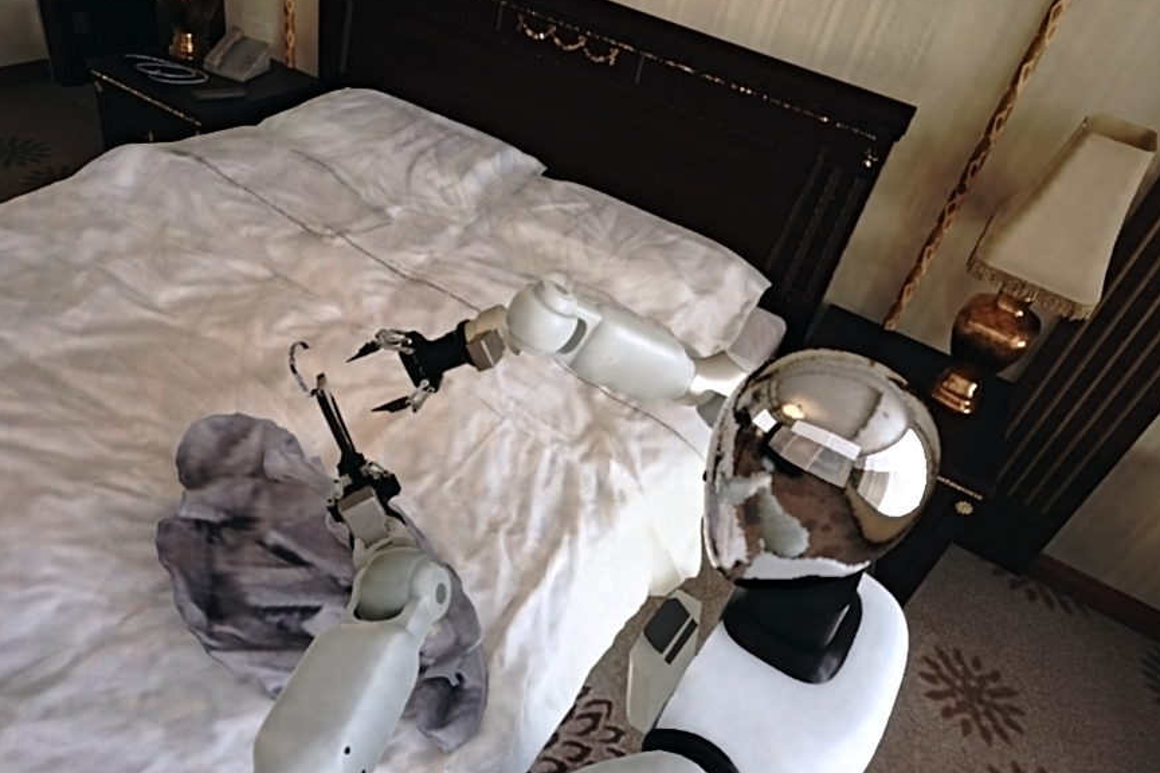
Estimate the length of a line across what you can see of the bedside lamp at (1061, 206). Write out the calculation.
Physical size: about 61.9 cm
Edge pixels: (998, 373), (1098, 111)
Size in pixels = sqrt((1098 - 998)^2 + (373 - 111)^2) = 280 px
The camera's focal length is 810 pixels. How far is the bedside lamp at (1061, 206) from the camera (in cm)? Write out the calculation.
Depth = focal length * physical size / size in pixels = 810 * 61.9 / 280 = 179.1 cm
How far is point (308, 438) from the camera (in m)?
1.579
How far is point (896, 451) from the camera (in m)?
0.574
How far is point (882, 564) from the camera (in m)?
2.127
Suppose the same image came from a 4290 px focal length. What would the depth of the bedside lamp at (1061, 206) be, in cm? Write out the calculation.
Depth = focal length * physical size / size in pixels = 4290 * 61.9 / 280 = 948.4 cm
